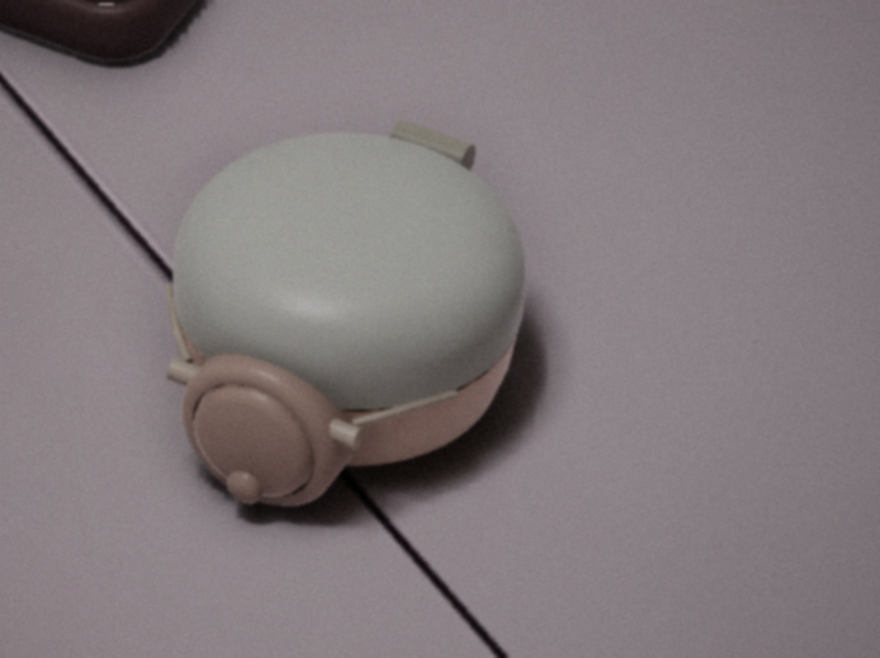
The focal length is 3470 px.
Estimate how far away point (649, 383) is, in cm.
60.7
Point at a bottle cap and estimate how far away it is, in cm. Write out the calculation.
Location: (293, 266)
Endpoints: (166, 373), (516, 229)
Size in pixels = √((516 − 166)² + (373 − 229)²) = 378 px
True size ≈ 6.4 cm
Distance = focal length × true size / size in pixels = 3470 × 6.4 / 378 = 58.8 cm
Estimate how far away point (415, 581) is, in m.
0.577
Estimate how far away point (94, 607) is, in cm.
57.4
